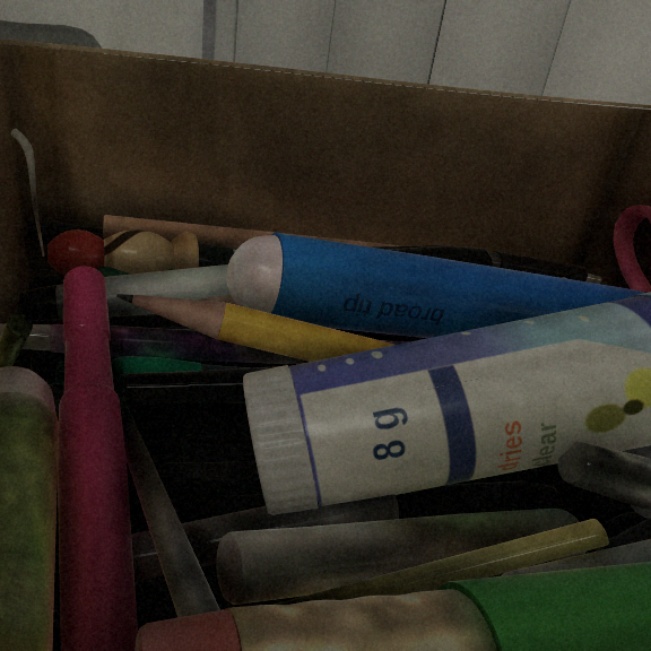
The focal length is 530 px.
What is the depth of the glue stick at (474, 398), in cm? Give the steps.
Actual size ≈ 2.2 cm
Edge pixels: (461, 331), (490, 476)
Size in the image = √((490 − 461)² + (476 − 331)²) = 148 px
Depth = focal length × actual size ÷ size in the image = 530 × 2.2 ÷ 148 = 7.9 cm
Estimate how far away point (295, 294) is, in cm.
10.3
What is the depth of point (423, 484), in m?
0.08
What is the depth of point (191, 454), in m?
0.11
